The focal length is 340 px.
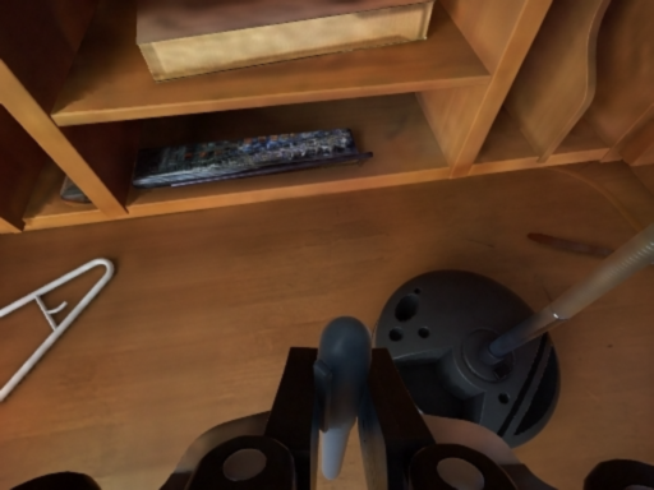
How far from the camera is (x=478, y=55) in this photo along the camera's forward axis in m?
0.221

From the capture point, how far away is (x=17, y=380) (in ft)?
1.130

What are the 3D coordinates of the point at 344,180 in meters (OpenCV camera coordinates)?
(0.014, -0.052, 0.275)

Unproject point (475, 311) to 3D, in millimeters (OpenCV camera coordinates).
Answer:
(134, 60, 305)

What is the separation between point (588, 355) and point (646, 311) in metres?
0.098

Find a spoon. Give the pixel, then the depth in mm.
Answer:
(579, 246), 420 mm

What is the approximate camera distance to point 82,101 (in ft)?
0.645

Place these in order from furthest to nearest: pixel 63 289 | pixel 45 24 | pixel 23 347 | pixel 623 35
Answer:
pixel 63 289 → pixel 23 347 → pixel 623 35 → pixel 45 24

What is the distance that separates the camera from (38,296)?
0.394 m

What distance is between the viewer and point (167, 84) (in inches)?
8.08

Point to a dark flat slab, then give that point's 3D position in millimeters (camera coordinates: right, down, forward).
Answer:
(146, 174), at (-140, -55, 264)

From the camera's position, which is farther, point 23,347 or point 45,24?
point 23,347

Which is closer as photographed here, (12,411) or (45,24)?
(45,24)

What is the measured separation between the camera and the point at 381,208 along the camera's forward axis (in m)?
0.464

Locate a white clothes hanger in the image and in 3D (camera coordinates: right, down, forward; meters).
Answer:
(38, 355), at (-0.302, 0.116, 0.357)

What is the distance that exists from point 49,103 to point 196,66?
3.27 inches

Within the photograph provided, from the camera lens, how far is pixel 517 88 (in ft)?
0.987

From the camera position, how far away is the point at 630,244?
0.133 m

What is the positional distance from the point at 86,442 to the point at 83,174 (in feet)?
0.851

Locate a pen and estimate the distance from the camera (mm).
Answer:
(335, 392), 64 mm

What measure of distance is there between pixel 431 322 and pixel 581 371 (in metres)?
0.187
